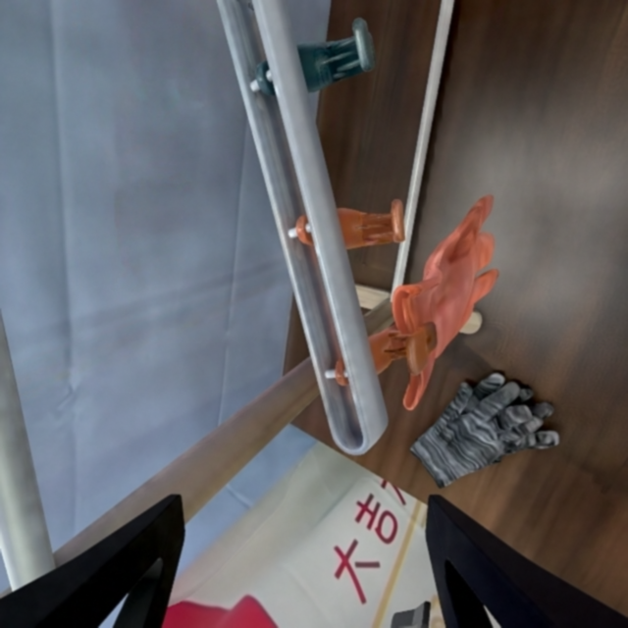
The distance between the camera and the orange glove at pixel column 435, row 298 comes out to 9.2 in.
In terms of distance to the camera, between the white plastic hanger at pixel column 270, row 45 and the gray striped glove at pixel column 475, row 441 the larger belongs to the gray striped glove.
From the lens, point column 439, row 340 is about 9.5 in away.
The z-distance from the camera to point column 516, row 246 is 16.8 in.
